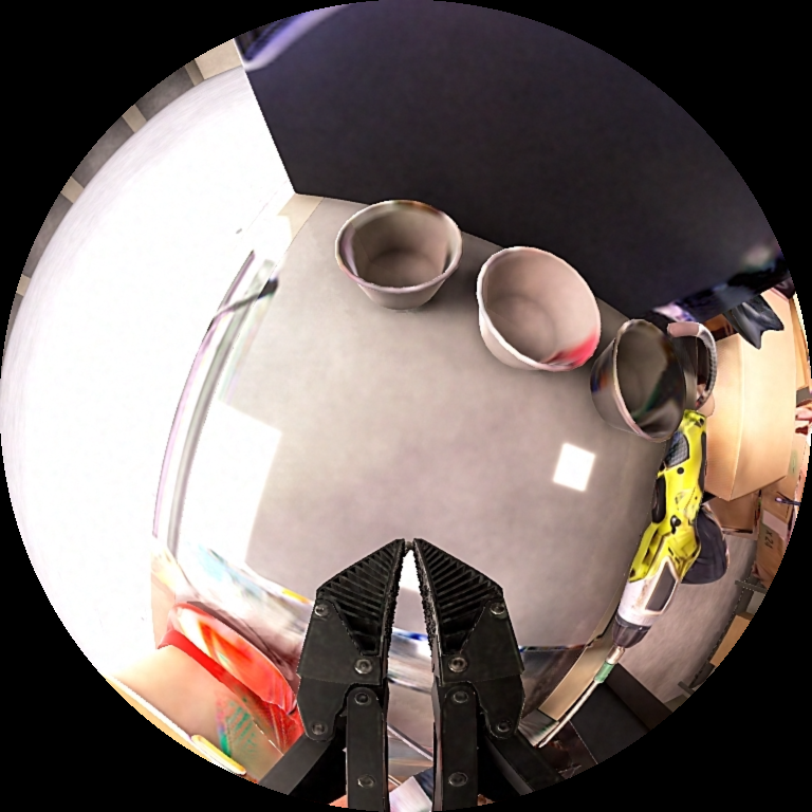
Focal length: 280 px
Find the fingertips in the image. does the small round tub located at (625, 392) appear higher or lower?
higher
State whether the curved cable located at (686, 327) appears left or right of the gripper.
right
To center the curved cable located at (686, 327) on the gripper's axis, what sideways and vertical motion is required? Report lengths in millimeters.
right by 192 millimeters and up by 121 millimeters
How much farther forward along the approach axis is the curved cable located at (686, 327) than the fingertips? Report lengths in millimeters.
25 millimeters
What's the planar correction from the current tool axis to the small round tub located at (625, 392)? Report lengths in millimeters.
right by 186 millimeters and up by 62 millimeters
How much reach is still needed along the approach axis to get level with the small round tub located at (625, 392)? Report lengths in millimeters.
81 millimeters
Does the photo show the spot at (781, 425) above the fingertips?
yes
